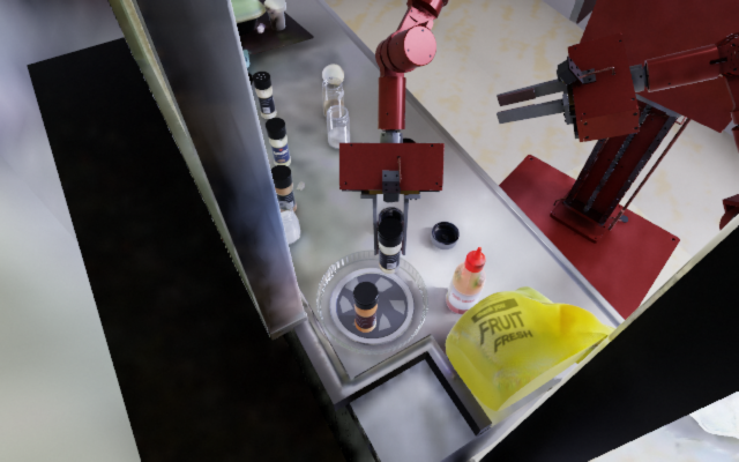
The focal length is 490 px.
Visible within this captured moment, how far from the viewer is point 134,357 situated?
5.278 ft

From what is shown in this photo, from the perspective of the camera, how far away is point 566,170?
209.9cm

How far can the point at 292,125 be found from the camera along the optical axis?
45.99 inches

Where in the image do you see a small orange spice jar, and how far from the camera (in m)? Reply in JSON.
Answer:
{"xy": [366, 323], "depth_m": 0.828}

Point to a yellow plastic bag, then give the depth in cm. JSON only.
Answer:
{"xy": [520, 357], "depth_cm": 64.4}

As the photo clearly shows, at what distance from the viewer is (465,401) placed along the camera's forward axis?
0.762 m

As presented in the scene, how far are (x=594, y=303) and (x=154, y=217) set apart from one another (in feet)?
5.400

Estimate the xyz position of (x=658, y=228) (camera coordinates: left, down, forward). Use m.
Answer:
(-0.947, -0.009, 1.597)

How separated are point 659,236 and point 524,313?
3.760 ft

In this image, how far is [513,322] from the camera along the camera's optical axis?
2.231ft

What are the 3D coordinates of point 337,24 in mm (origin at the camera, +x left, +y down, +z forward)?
(92, -594, 1406)

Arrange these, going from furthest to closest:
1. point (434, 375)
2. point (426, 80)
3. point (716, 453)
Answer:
point (426, 80), point (716, 453), point (434, 375)

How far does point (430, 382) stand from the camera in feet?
2.685

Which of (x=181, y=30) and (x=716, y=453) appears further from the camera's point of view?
(x=716, y=453)

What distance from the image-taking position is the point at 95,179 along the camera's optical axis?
204.4 cm

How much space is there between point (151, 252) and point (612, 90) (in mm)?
1675

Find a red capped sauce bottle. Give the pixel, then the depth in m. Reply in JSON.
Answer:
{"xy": [471, 289], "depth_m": 0.811}

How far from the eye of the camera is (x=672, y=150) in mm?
2172

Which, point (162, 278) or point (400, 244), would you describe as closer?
point (400, 244)

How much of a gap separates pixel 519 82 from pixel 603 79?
1888 millimetres
